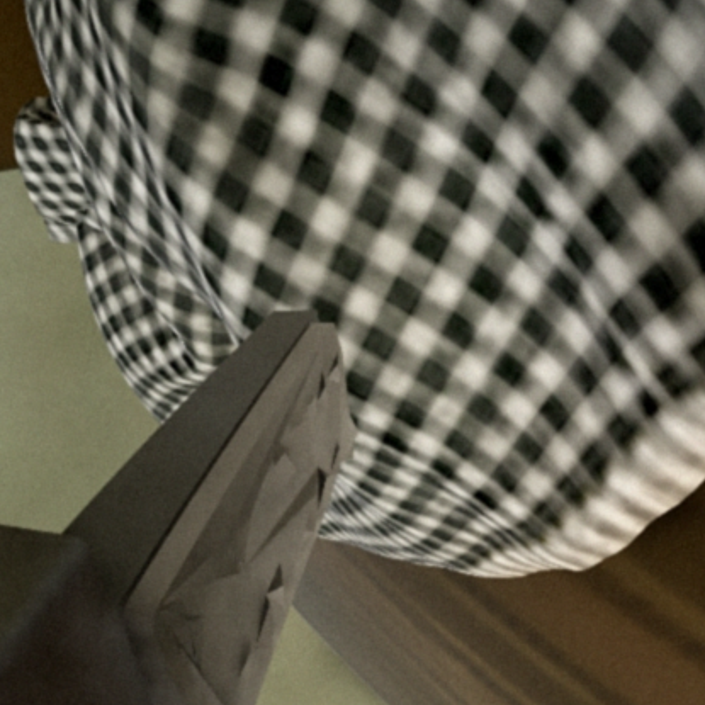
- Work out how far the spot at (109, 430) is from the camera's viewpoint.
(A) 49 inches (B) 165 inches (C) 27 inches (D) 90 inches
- C
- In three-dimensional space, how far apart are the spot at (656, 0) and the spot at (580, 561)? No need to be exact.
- 4 inches
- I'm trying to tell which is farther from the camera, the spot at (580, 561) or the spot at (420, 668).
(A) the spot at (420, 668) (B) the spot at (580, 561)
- A
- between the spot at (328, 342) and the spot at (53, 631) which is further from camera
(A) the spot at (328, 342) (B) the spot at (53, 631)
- A
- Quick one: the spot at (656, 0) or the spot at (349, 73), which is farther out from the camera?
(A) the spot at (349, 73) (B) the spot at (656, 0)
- A
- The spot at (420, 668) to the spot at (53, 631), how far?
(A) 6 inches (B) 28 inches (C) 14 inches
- C
